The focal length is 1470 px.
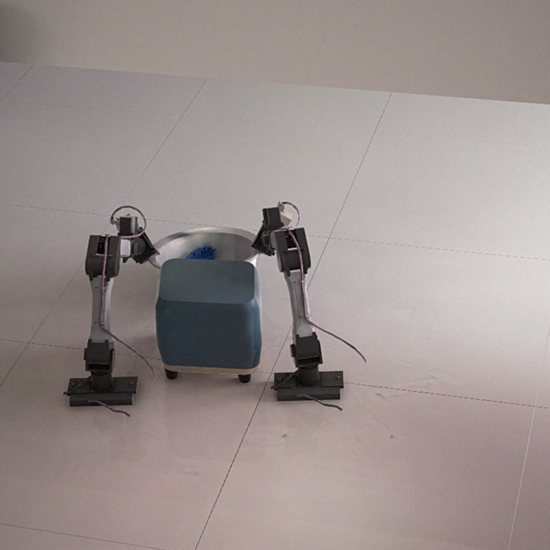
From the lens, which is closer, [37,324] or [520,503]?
[520,503]

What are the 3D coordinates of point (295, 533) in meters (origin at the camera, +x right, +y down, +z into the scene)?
(0.054, 0.685, 3.894)

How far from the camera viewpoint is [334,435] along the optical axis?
13.860ft

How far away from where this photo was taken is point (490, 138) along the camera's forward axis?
223.91 inches

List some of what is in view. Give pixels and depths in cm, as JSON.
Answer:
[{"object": "blue-grey stool", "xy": [188, 316], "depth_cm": 431.0}]

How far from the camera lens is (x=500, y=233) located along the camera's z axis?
510.7cm

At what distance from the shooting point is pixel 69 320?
477.0 cm

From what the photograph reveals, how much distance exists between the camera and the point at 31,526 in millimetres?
3958

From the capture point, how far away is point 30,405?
14.444 feet

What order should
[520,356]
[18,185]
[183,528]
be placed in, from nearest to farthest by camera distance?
[183,528] → [520,356] → [18,185]

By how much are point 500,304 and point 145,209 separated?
1.382 meters

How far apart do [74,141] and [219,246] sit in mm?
1116

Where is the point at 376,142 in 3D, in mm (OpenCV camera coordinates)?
(394, -516, 5702)

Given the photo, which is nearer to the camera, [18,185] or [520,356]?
[520,356]

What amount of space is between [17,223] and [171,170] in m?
0.641

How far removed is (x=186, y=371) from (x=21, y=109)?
205.8cm

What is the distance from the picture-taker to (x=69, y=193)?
215.19 inches

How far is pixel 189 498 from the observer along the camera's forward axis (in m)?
4.025
